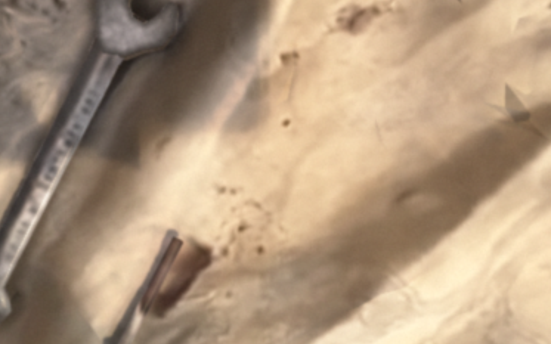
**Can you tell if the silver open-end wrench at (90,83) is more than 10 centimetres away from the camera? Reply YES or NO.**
YES.

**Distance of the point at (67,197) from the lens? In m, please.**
0.166 metres.

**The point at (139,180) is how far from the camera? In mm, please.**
169 millimetres.

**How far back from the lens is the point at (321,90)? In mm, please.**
175 millimetres.

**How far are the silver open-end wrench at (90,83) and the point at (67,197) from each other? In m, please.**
0.038 metres.

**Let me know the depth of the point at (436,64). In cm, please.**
17.7 centimetres.

